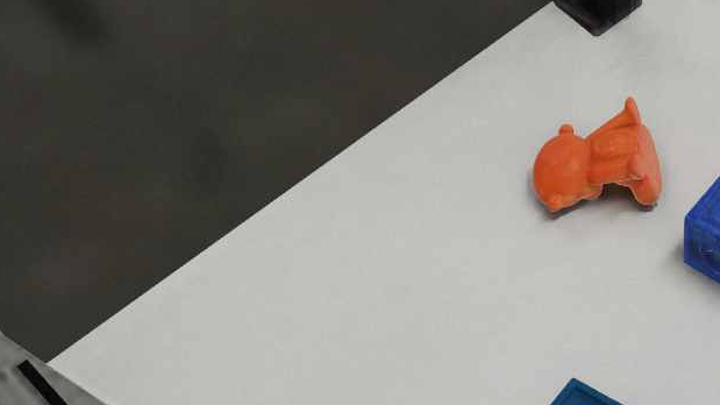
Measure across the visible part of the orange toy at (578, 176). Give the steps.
True span ≈ 8.7 cm
Edge pixels: (536, 195), (654, 144)
Apparent span = √((654 - 536)² + (195 - 144)²) = 129 px
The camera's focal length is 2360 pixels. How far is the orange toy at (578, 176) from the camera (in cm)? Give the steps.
Distance = focal length × true span / apparent span = 2360 × 8.7 / 129 = 159.2 cm
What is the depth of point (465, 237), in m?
1.565
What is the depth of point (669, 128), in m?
1.606
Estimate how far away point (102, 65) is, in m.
2.471
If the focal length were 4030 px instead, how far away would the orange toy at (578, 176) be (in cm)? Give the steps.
Distance = focal length × true span / apparent span = 4030 × 8.7 / 129 = 271.8 cm
